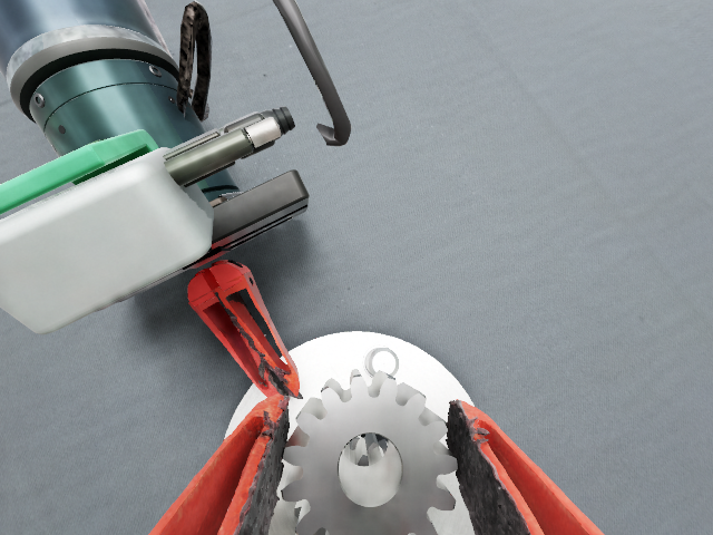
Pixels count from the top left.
camera to the surface at (272, 11) distance pls
24.3 centimeters
Could you estimate how far the surface at (677, 213) is from the camera?
20.6 centimeters
the surface at (621, 318) or the surface at (124, 19) nearer to camera
the surface at (124, 19)
how far is it the surface at (621, 318) to the surface at (569, 158)
10.7 centimeters
Does the gap between the lens and the surface at (569, 158) exceed 30 centimeters?
no
